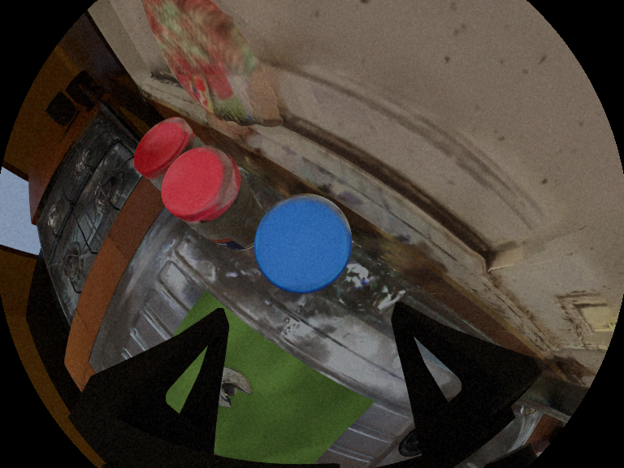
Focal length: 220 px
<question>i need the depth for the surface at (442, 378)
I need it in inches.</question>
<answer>Along the camera's viewing axis, the surface at (442, 378) is 9.8 in out.</answer>
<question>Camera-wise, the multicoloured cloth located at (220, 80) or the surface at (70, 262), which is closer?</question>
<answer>From the camera's viewpoint, the closer of the multicoloured cloth located at (220, 80) and the surface at (70, 262) is the multicoloured cloth located at (220, 80).</answer>
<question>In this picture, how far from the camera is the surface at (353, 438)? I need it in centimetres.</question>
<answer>Measured from the camera, the surface at (353, 438) is 22.8 cm away.</answer>
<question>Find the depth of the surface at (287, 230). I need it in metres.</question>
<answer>The range from the camera to the surface at (287, 230) is 0.148 m.</answer>
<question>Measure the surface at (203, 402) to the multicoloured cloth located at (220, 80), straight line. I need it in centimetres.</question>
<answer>The distance of the surface at (203, 402) from the multicoloured cloth located at (220, 80) is about 19.1 cm.</answer>
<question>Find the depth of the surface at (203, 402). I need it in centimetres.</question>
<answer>The estimated depth of the surface at (203, 402) from the camera is 6.8 cm.</answer>
